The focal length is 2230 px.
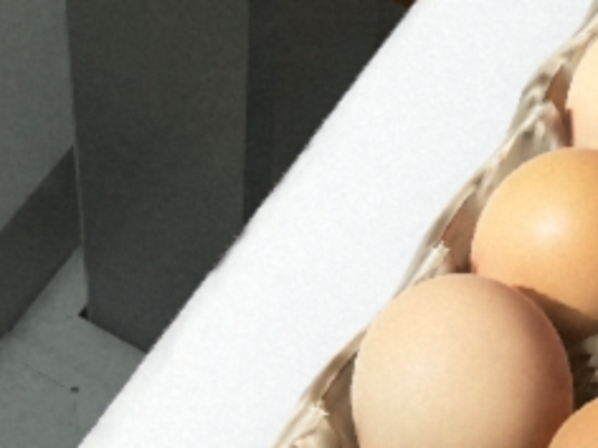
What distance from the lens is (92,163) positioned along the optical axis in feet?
3.890

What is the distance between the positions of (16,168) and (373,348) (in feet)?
2.676

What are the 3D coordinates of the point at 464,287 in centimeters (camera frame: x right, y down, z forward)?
(3.3, 1.3, 44.5)

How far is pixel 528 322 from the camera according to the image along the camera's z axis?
0.443 m

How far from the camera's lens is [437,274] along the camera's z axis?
1.539 ft

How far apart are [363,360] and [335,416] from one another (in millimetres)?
27

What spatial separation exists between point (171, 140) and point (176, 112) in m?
0.026

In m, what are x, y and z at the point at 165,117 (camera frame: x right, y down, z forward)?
(-0.066, -0.053, 1.110)

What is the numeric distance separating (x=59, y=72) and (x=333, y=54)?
0.208 metres

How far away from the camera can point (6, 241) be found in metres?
1.258

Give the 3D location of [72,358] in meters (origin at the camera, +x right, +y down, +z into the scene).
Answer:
(-0.133, 0.079, 1.319)

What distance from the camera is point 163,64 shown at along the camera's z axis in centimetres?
107.4

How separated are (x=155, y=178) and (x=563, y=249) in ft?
2.349

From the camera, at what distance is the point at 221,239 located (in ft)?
3.838

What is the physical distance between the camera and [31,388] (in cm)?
130.4

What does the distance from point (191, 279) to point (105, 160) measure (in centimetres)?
8.9

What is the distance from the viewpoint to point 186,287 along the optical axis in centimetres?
123.2

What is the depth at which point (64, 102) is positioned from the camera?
126.3 centimetres
